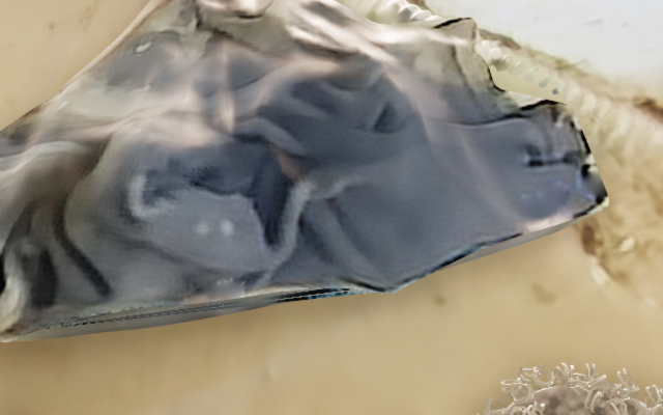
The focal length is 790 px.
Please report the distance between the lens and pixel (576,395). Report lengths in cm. Depth: 21.6 centimeters.
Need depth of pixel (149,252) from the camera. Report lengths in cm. Somewhere near 23.3 centimeters.
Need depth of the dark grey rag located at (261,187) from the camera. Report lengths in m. Close to 0.246 meters.
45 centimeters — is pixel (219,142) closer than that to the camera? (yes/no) Yes
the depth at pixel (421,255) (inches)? Somewhere near 9.5 inches.
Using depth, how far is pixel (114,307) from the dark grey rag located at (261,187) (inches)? Straight line: 2.3 inches.
